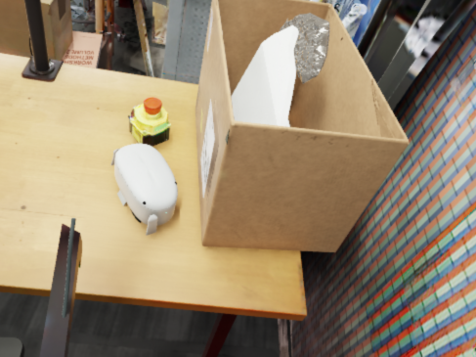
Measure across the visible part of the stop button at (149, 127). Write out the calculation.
True size ~ 9.5 cm
Edges: (141, 103), (156, 144)
Size in the image = sqrt((156 - 141)**2 + (144 - 103)**2) = 44 px
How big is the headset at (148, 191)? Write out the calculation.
True size ~ 16.9 cm
Edges: (126, 145), (164, 222)
Size in the image = sqrt((164 - 126)**2 + (222 - 145)**2) = 86 px
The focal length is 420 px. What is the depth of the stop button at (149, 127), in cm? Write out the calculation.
Depth = focal length * true size / size in the image = 420 * 9.5 / 44 = 90.7 cm
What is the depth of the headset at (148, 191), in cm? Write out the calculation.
Depth = focal length * true size / size in the image = 420 * 16.9 / 86 = 82.5 cm
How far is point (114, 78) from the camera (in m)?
1.065
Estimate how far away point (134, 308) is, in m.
1.565
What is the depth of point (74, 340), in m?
1.453
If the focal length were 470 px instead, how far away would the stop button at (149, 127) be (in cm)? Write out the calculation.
Depth = focal length * true size / size in the image = 470 * 9.5 / 44 = 101.5 cm
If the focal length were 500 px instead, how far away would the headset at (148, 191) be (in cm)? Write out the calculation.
Depth = focal length * true size / size in the image = 500 * 16.9 / 86 = 98.3 cm
